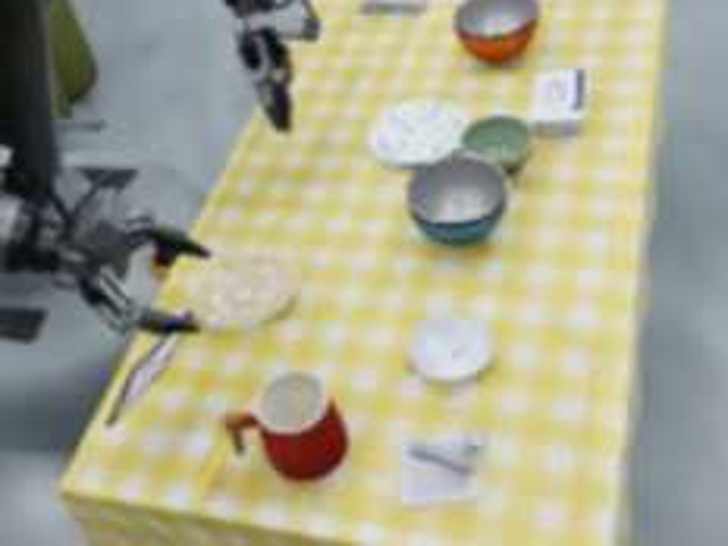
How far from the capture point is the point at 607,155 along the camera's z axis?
1267 mm

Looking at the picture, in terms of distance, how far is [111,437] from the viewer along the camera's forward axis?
42.01 inches

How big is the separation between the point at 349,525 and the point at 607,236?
0.477 meters

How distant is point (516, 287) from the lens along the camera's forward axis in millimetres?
1132

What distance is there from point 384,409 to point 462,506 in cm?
14.6

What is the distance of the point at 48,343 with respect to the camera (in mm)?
1363

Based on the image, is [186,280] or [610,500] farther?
[186,280]

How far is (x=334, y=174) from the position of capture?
4.369 ft

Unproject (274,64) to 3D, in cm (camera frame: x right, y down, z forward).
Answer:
(-11.9, -27.2, 124.0)

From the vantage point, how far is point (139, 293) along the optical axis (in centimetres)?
140.4

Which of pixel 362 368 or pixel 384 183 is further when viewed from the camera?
pixel 384 183

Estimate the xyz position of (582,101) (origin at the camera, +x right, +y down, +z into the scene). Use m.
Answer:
(0.285, -0.224, 1.300)

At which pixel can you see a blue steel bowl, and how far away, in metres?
[465, 211], 1.222 metres

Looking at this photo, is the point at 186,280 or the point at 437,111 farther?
the point at 437,111

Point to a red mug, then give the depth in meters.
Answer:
(318, 428), 0.939 meters

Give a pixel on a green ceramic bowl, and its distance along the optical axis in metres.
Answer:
[513,139], 1.285 metres

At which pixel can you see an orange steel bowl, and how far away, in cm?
(484, 29), 147.9 cm

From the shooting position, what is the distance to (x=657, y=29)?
1.439 m

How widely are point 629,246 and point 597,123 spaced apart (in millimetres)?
232

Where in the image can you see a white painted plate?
(393, 136)

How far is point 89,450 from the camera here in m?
1.059

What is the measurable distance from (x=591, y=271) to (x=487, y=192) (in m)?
0.165
